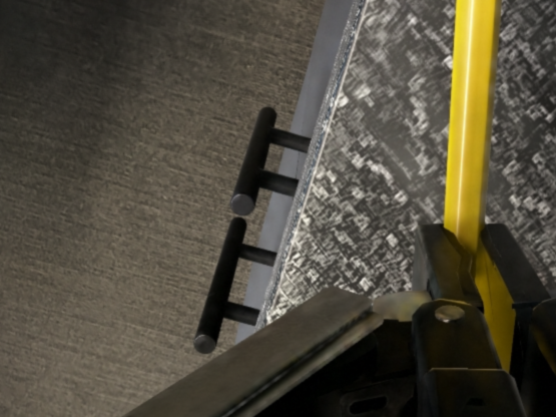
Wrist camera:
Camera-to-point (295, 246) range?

Around 23.9 centimeters.

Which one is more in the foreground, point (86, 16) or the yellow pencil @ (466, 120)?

That's the yellow pencil @ (466, 120).

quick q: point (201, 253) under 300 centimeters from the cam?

Yep

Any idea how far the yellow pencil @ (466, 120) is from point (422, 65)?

Looks like 6.7 centimeters.

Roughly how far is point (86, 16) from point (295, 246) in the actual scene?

About 92.4 centimeters, straight-line.

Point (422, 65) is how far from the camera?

21.6 centimeters from the camera.

